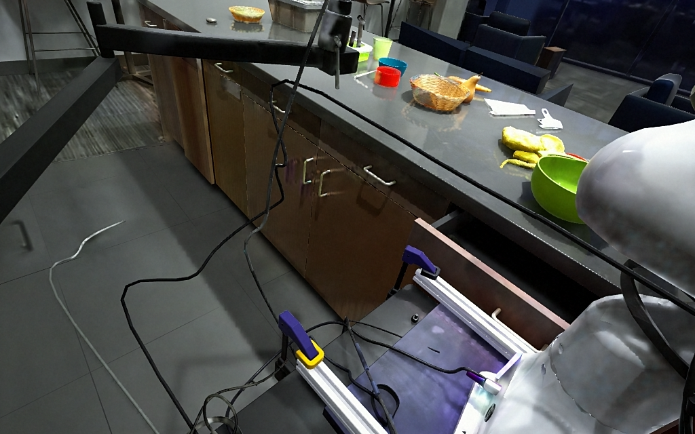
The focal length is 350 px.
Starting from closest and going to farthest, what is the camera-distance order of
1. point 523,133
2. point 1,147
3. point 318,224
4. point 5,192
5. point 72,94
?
1. point 5,192
2. point 1,147
3. point 72,94
4. point 523,133
5. point 318,224

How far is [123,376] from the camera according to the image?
123.7 centimetres

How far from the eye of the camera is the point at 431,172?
32.94 inches

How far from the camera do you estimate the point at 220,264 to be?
1.698 m

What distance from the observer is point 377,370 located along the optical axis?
500 millimetres

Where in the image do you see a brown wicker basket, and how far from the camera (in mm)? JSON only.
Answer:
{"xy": [434, 89], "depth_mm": 1285}

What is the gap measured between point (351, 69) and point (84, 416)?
1.374 metres

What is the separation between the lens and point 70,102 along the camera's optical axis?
1.025 ft

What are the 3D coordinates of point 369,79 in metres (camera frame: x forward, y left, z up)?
(1.334, -0.085, 0.531)

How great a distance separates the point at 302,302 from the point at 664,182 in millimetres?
1472

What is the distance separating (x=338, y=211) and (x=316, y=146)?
9.26 inches

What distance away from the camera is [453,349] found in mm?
547

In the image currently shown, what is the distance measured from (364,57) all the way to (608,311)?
1.420 m

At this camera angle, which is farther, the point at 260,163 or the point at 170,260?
the point at 170,260

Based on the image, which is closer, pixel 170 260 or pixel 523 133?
pixel 523 133

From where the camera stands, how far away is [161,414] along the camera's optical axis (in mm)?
1162

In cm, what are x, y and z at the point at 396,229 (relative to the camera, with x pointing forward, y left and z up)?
(102.5, -14.3, -3.7)

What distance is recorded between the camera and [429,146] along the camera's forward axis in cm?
95.0
